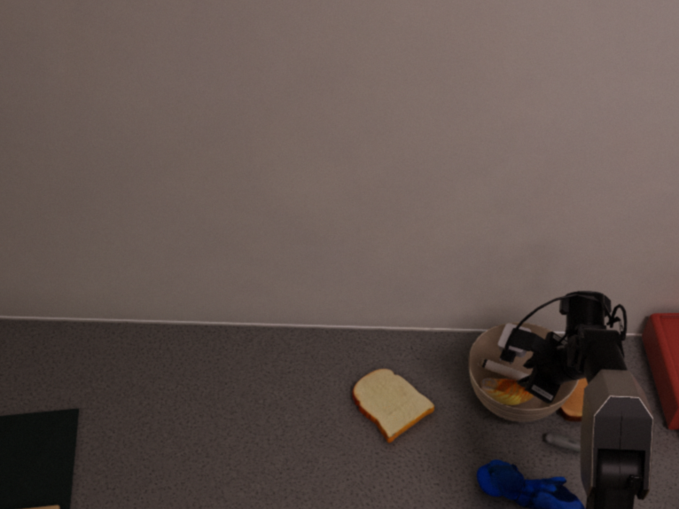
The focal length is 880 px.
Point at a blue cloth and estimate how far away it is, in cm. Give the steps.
Pixel: (542, 499)
Endpoints: (477, 469), (584, 506)
Apparent size = √((584 − 477)² + (506 − 469)²) = 113 px
Actual size ≈ 17.9 cm
Depth = focal length × actual size / apparent size = 880 × 17.9 / 113 = 139.4 cm
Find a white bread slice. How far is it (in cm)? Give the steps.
Pixel: (394, 412)
Endpoints: (369, 420), (409, 383)
Apparent size = √((409 − 369)² + (420 − 383)²) = 54 px
Actual size ≈ 10.0 cm
Depth = focal length × actual size / apparent size = 880 × 10.0 / 54 = 163.0 cm
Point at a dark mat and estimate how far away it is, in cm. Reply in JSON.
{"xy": [6, 474], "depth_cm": 143.5}
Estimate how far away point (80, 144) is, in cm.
133.3
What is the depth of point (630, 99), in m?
1.282
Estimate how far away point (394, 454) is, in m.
1.505
